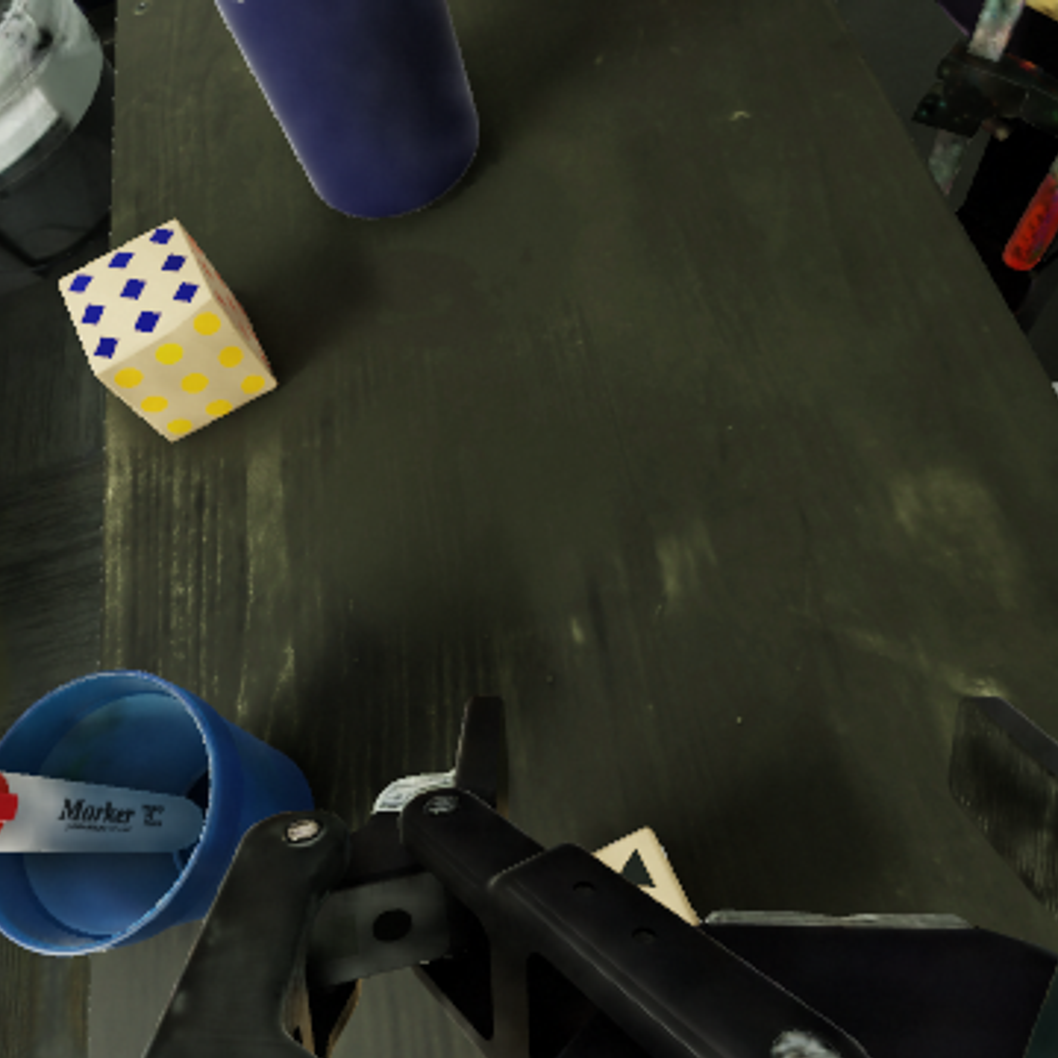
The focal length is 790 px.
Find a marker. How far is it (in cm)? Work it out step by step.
Pixel: (101, 827)
Edge pixels: (94, 785), (94, 851)
Size in the image = 851 - 785 = 66 px
True size ≈ 2.0 cm
Depth = focal length * true size / size in the image = 790 * 2.0 / 66 = 23.9 cm
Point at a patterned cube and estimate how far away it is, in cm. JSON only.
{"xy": [171, 333], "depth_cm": 31.1}
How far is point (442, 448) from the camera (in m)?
0.331
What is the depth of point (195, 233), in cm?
41.0
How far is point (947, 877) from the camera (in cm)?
23.9
